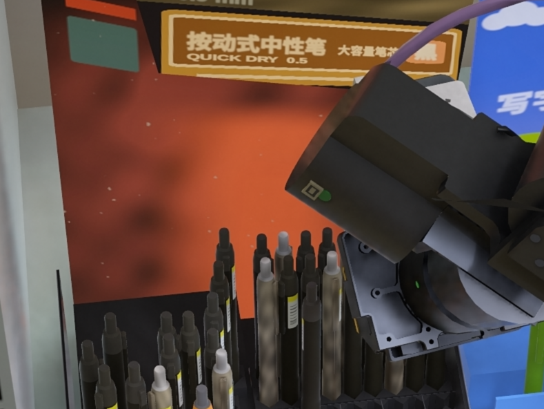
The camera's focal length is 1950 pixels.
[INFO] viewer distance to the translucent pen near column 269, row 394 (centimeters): 115
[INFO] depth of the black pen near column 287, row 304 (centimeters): 110
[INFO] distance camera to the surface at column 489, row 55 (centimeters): 107
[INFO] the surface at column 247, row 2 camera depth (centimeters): 101
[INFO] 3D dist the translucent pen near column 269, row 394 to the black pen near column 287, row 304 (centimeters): 7
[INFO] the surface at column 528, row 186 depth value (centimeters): 78
